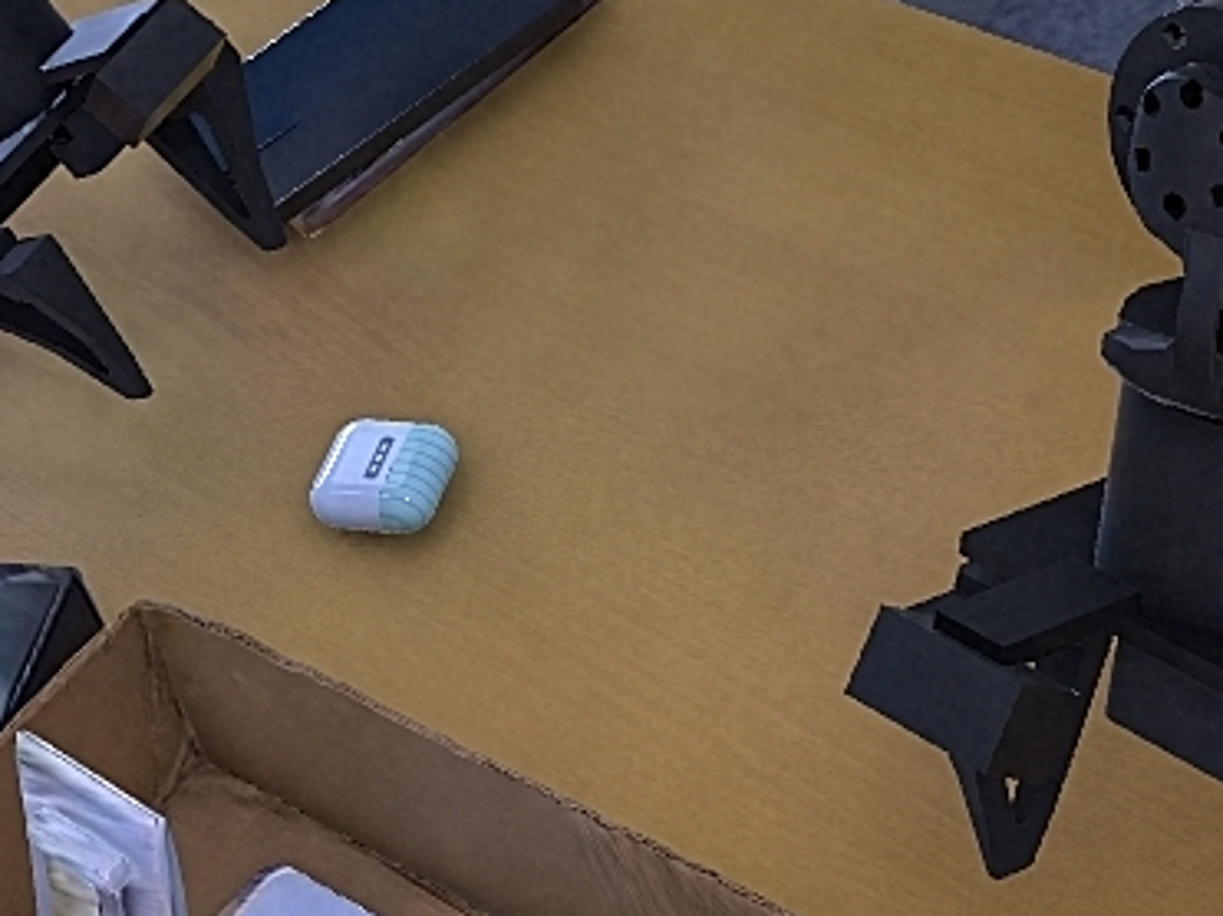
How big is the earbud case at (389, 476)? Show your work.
Physical size ≈ 4.6 cm
Edges: (320, 470), (448, 482)
Apparent size = √((448 − 320)² + (482 − 470)²) = 129 px
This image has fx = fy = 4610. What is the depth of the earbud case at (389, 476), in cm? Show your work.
Depth = focal length × physical size ÷ apparent size = 4610 × 4.6 ÷ 129 = 164.4 cm
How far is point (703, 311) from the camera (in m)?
1.645
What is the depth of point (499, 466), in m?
1.620
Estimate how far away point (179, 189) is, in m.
1.783
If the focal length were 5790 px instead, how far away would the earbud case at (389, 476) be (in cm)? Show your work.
Depth = focal length × physical size ÷ apparent size = 5790 × 4.6 ÷ 129 = 206.5 cm
